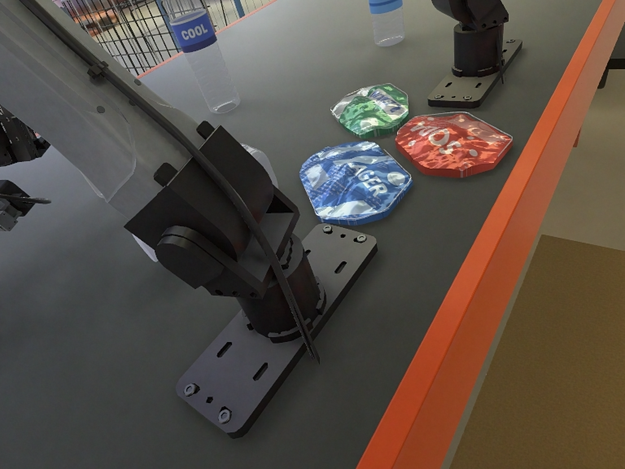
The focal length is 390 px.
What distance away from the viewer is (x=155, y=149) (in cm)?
21.7

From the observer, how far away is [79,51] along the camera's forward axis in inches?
7.89

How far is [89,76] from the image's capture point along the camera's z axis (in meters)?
0.20

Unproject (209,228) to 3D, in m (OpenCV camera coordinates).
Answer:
(-0.059, -0.004, 0.225)

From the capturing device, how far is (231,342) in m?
0.31

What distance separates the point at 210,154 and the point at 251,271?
0.259 feet

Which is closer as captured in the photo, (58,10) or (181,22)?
(58,10)

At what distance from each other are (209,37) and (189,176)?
1.688 feet

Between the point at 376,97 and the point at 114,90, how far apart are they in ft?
1.41

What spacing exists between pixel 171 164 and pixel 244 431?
0.18m

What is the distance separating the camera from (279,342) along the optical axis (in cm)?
29.7

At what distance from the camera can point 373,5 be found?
2.316 ft

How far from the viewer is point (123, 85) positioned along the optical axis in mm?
208

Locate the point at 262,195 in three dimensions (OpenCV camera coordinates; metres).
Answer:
(-0.034, -0.027, 0.263)

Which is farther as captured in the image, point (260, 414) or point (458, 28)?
point (458, 28)

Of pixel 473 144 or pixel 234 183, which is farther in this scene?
pixel 473 144

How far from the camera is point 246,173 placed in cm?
25.4
